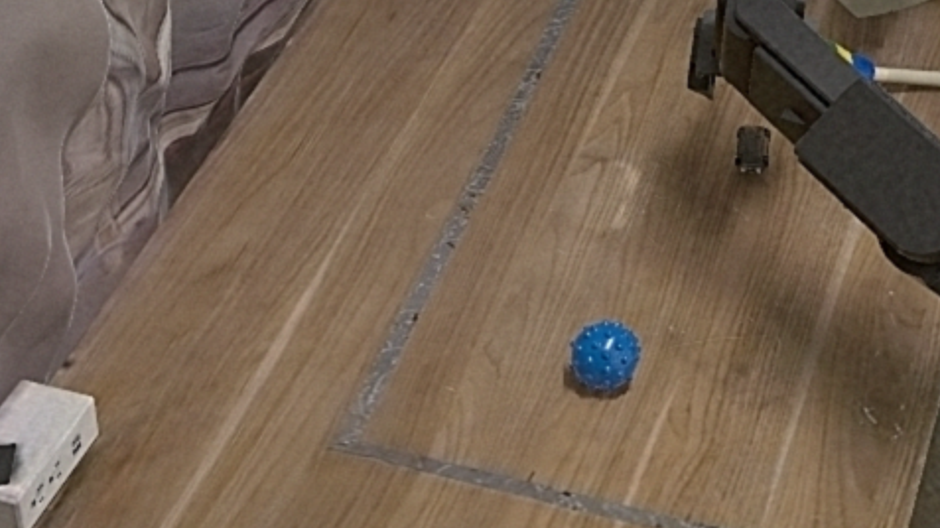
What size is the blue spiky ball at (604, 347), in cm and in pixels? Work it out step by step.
Real size ~ 6.1 cm
Endpoints: (604, 321), (604, 391)
Apparent size = 391 - 321 = 70 px
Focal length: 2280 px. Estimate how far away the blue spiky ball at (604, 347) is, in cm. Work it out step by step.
Depth = focal length * real size / apparent size = 2280 * 6.1 / 70 = 198.7 cm
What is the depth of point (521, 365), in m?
2.004
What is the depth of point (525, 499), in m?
1.874
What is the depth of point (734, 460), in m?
1.904
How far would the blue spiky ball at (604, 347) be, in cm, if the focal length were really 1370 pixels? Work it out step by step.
Depth = focal length * real size / apparent size = 1370 * 6.1 / 70 = 119.4 cm
